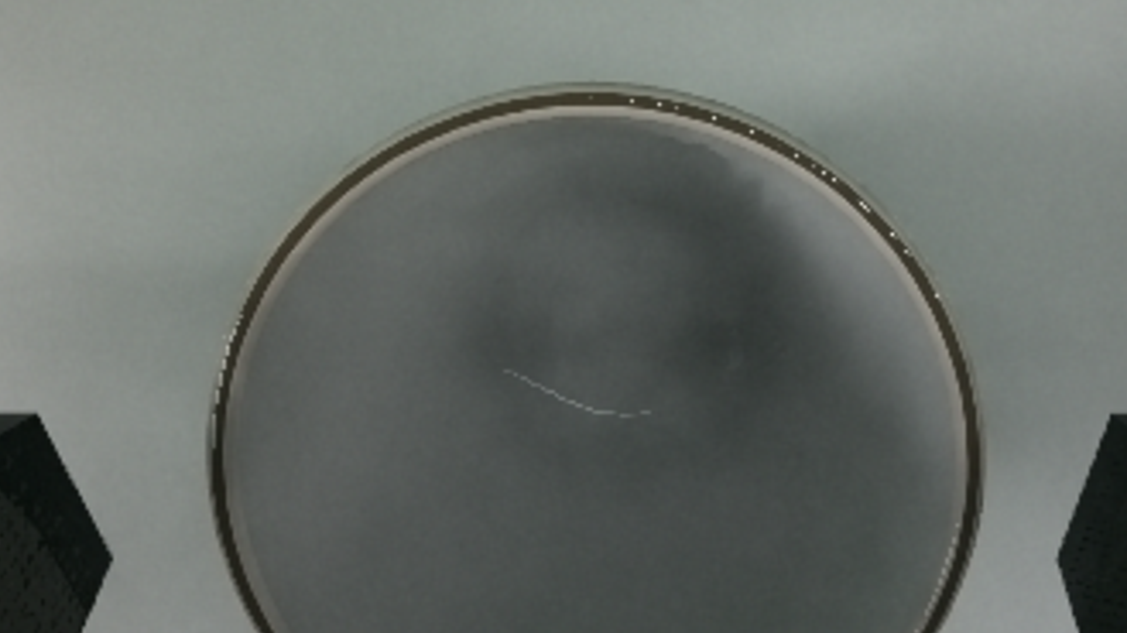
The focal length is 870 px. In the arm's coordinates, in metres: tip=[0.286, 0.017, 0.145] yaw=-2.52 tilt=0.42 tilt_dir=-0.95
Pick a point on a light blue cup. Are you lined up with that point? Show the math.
Light blue cup: at (491, 422)
Where the gripper would land: (613, 339)
Error right in the picture ≈ -0.020 m
Error up in the picture ≈ -0.012 m
Picture right, in the arm's axes = (cos(yaw), sin(yaw)) = (cos(-2.52), sin(-2.52)) = (-0.813, -0.582)
Picture up, in the arm's axes = (-sin(yaw), cos(yaw)) = (0.582, -0.813)
Move = error right × picture right + error up × picture up = -0.020 × (-0.813, -0.582) + (-0.012) × (0.582, -0.813) = (0.009, 0.021) m
Goal = tip + move = (0.286, 0.017) + (0.009, 0.021) = (0.295, 0.038) m
Distance to move = √(0.009² + 0.021²) = 0.023 m
Lined up (within 0.02 m)? 0.023 ≥ 0.02, so no
